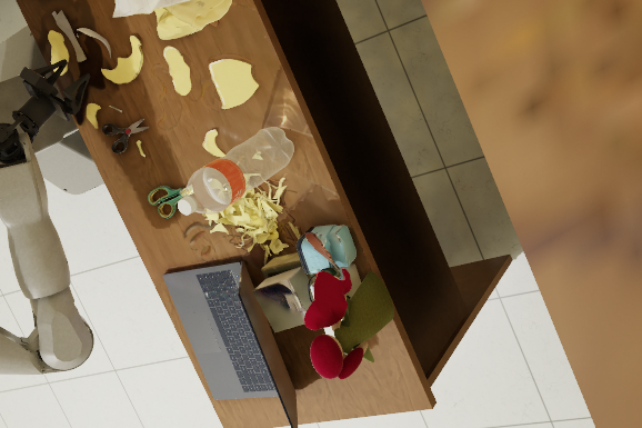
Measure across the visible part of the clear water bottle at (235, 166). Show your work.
Physical size ≈ 8.0 cm
Endpoints: (226, 153), (251, 188)
Size in the image = √((251 − 226)² + (188 − 153)²) = 43 px
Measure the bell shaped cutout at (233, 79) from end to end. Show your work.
Physical size ≈ 9.4 cm
Endpoints: (226, 59), (242, 103)
Size in the image = √((242 − 226)² + (103 − 59)²) = 47 px
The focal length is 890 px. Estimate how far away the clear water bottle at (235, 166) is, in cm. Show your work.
Depth = focal length × physical size ÷ size in the image = 890 × 8.0 ÷ 43 = 165.6 cm
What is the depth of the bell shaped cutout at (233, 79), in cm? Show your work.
Depth = focal length × physical size ÷ size in the image = 890 × 9.4 ÷ 47 = 178.0 cm
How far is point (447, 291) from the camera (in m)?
2.10
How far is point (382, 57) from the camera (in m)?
2.38
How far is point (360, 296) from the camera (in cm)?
172.7
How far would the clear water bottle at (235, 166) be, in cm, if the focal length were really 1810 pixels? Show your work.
Depth = focal length × physical size ÷ size in the image = 1810 × 8.0 ÷ 43 = 336.7 cm
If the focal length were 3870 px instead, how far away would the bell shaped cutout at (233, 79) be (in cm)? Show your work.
Depth = focal length × physical size ÷ size in the image = 3870 × 9.4 ÷ 47 = 774.0 cm
